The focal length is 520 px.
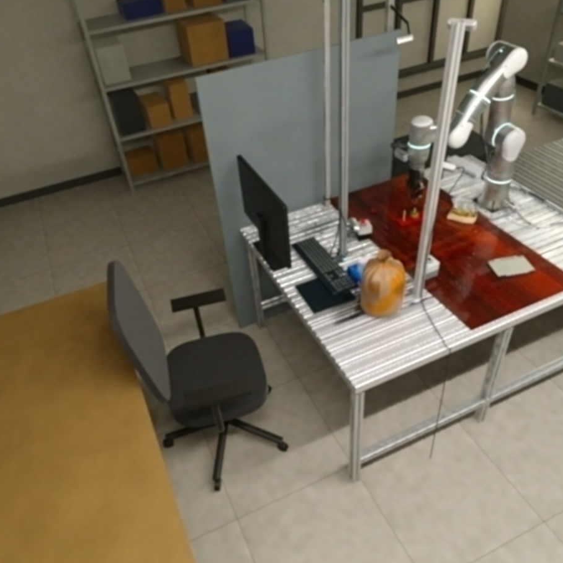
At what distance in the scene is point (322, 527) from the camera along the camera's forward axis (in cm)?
232.5

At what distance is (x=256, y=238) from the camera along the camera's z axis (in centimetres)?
274.0

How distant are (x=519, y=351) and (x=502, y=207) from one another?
0.858 meters

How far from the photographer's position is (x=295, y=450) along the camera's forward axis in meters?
2.622

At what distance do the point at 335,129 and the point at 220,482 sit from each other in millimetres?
1862

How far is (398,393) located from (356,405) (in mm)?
845

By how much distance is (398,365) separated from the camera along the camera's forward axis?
203.6 centimetres

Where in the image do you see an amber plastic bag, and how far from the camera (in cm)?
(380, 277), 211.7 cm

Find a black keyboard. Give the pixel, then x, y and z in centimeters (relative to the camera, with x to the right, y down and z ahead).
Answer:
[311,249], at (14.8, -16.1, 260.8)

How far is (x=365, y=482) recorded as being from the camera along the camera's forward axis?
2.471m

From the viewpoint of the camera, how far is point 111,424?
194.2 cm

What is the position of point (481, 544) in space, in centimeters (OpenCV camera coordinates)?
(84.8, 111.2, 223.0)

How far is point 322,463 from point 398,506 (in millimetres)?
395

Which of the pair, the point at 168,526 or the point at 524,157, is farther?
the point at 524,157

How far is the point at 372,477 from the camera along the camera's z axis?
248.7 centimetres

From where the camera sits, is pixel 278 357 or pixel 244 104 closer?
pixel 244 104

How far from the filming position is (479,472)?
2.473 meters

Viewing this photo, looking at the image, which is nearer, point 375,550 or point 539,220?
point 375,550

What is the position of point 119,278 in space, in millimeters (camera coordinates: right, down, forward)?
(-643, -12, 2062)
